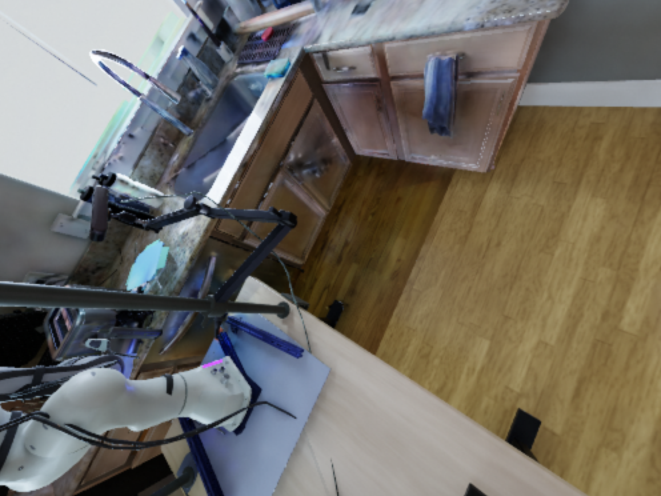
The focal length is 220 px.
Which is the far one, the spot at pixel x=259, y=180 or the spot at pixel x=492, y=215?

spot at pixel x=492, y=215

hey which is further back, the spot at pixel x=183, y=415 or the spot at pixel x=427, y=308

spot at pixel x=427, y=308

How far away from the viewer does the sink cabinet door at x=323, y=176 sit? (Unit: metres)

1.47

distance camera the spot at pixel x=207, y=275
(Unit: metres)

0.97

